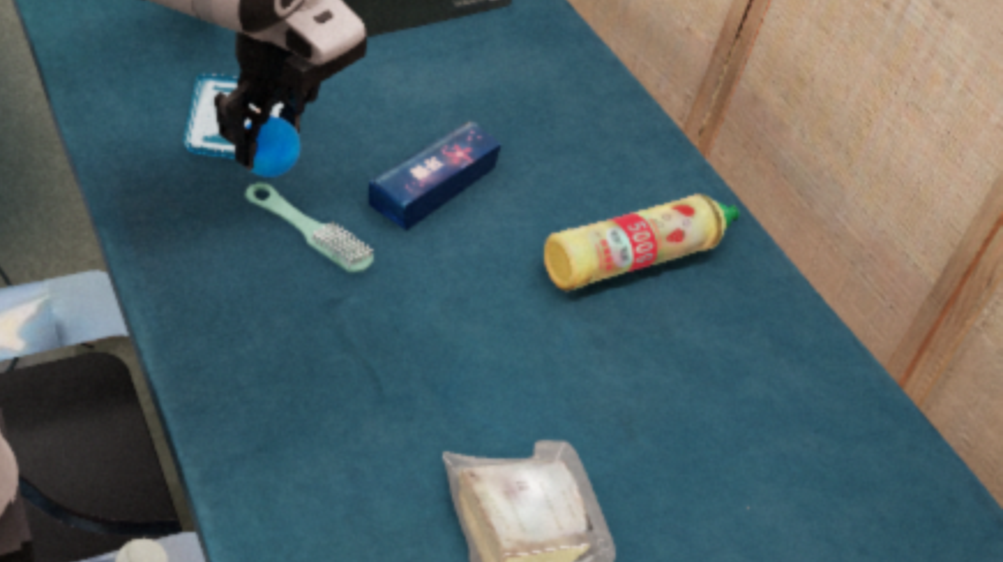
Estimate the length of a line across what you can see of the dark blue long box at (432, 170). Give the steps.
Actual size ≈ 6.1 cm
Endpoints: (419, 152), (451, 197)
Size in pixels = √((451 - 419)² + (197 - 152)²) = 55 px
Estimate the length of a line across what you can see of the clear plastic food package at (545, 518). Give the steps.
Actual size ≈ 11.8 cm
Endpoints: (464, 534), (599, 508)
Size in pixels = √((599 - 464)² + (534 - 508)²) = 137 px
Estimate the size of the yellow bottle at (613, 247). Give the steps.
Actual size ≈ 20.0 cm
Endpoints: (546, 266), (723, 218)
Size in pixels = √((723 - 546)² + (266 - 218)²) = 183 px
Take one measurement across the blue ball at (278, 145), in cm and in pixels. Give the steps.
Actual size ≈ 5.9 cm
Endpoints: (273, 177), (282, 120)
Size in pixels = √((282 - 273)² + (177 - 120)²) = 58 px
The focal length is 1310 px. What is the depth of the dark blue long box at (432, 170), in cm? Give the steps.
Distance = focal length · actual size / size in pixels = 1310 · 6.1 / 55 = 145.3 cm
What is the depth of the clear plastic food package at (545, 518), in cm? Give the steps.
Distance = focal length · actual size / size in pixels = 1310 · 11.8 / 137 = 112.8 cm
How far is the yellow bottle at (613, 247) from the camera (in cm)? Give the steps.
Distance = focal length · actual size / size in pixels = 1310 · 20.0 / 183 = 143.2 cm
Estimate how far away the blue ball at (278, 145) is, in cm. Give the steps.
Distance = focal length · actual size / size in pixels = 1310 · 5.9 / 58 = 133.3 cm
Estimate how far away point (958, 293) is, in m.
1.58
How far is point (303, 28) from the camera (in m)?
1.19
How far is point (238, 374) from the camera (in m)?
1.22
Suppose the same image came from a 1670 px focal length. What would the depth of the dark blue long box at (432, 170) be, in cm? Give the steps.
Distance = focal length · actual size / size in pixels = 1670 · 6.1 / 55 = 185.2 cm
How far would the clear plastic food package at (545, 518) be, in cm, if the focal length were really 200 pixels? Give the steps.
Distance = focal length · actual size / size in pixels = 200 · 11.8 / 137 = 17.2 cm
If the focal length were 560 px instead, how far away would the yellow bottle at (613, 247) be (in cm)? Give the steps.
Distance = focal length · actual size / size in pixels = 560 · 20.0 / 183 = 61.2 cm
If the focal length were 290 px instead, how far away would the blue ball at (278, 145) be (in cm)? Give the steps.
Distance = focal length · actual size / size in pixels = 290 · 5.9 / 58 = 29.5 cm
